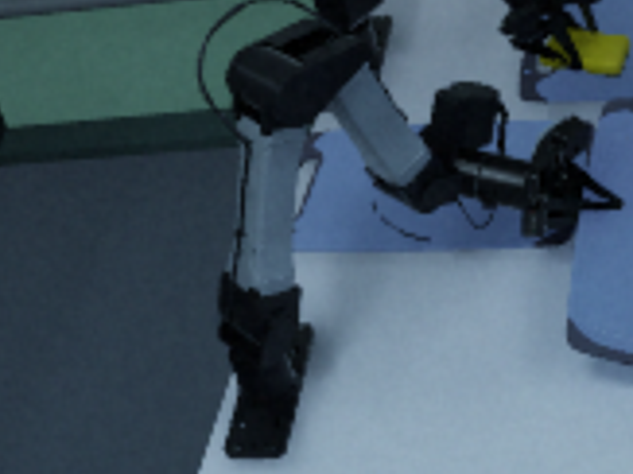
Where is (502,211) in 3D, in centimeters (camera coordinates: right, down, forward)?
(21.8, -3.0, 221.2)

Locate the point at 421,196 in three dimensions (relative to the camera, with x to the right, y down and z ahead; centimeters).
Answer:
(11.4, -4.5, 204.3)

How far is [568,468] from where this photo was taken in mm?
1899

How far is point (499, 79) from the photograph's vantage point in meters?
2.430

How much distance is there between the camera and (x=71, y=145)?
3851mm

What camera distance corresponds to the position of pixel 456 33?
2536mm

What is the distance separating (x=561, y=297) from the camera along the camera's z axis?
6.860 ft

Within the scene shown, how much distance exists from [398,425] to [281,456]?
13.0cm

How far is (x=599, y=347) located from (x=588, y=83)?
528mm

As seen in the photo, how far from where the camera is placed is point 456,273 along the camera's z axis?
216.2 centimetres

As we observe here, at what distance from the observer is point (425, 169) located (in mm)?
2035

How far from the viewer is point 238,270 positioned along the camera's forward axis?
6.473 feet

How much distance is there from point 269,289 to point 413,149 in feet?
0.731

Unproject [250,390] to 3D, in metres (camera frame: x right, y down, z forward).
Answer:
(-0.073, 0.170, 2.030)

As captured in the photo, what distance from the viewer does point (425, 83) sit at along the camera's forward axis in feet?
8.086
